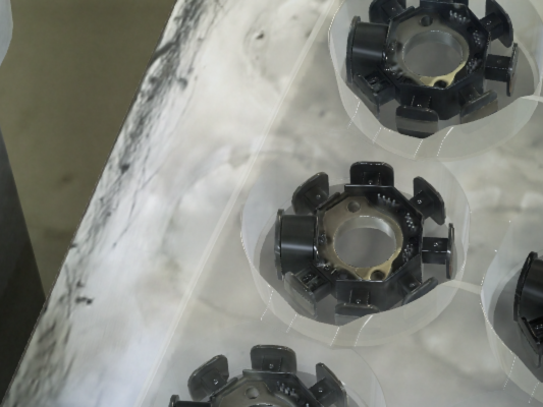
Looking at this photo, what's the depth of pixel (x=296, y=248)? Tell me briefly.

The camera is separated from pixel (x=296, y=248) by 1.13 m.

What's the distance to pixel (x=55, y=255) from the camera position? Tell me briefly.

The range from the camera to pixel (x=55, y=255) is 2.19 m.

what depth is pixel (x=20, y=191) at
Tell me briefly.

The photo places pixel (x=20, y=191) at a depth of 2.23 m.

Between pixel (x=413, y=223) and pixel (x=59, y=118), which is nearer the lens? Use a full sentence.

Comparing pixel (x=59, y=118) and pixel (x=413, y=223), the smaller distance from the camera belongs to pixel (x=413, y=223).

Estimate the real-world distance between pixel (x=380, y=202) and pixel (x=59, y=118). Use a full sentence.

Measured in 3D, the distance from pixel (x=380, y=202) to pixel (x=59, y=118) is 1.16 m.

What's the range from the camera to pixel (x=119, y=101)? Tell me briefly.

Pixel (x=119, y=101) sits 2.28 m from the camera.

